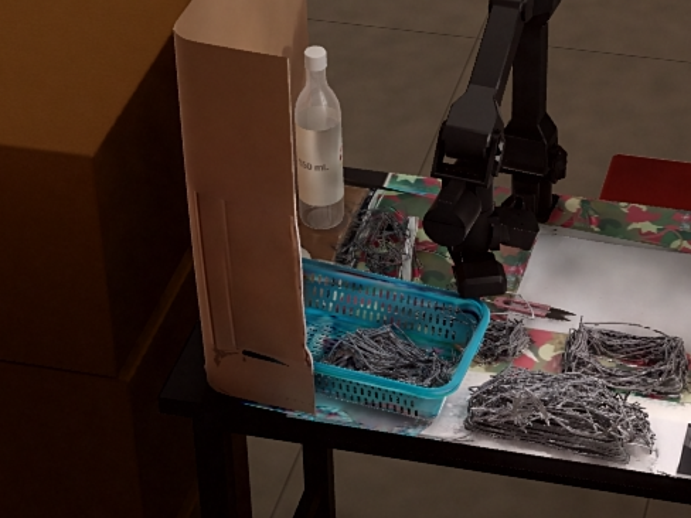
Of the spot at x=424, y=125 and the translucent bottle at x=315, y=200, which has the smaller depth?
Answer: the translucent bottle at x=315, y=200
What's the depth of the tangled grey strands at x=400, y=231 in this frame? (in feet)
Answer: 10.3 feet
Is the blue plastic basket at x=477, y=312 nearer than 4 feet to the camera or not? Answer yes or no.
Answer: no
